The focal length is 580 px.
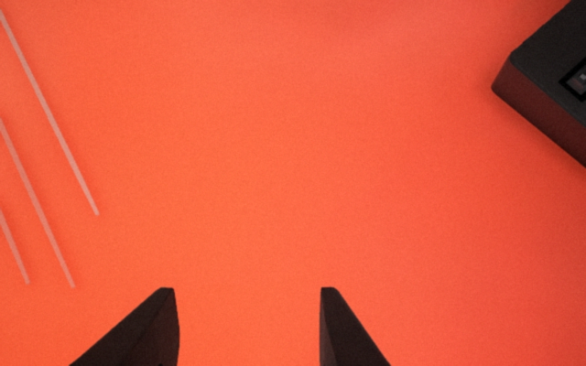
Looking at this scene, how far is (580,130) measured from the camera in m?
0.228

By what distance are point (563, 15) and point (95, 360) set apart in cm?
23.2

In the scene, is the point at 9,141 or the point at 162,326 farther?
the point at 9,141

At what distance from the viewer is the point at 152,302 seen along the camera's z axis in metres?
0.105

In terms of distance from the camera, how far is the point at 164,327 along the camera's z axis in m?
0.106

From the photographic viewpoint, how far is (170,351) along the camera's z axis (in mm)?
111

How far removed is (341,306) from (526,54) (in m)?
0.173

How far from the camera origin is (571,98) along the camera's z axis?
0.228m

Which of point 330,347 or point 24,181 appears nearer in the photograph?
point 330,347

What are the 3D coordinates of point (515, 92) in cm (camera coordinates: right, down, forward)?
(9.4, -3.8, 24.3)

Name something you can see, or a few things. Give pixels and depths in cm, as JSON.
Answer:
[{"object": "cable tie", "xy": [91, 199], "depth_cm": 24.0}]

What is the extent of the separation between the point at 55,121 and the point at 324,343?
0.197m

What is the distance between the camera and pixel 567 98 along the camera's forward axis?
0.750ft

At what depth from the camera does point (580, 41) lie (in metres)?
0.236

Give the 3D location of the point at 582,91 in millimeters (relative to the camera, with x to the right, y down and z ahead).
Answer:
(114, -36, 227)

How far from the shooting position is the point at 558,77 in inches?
9.10
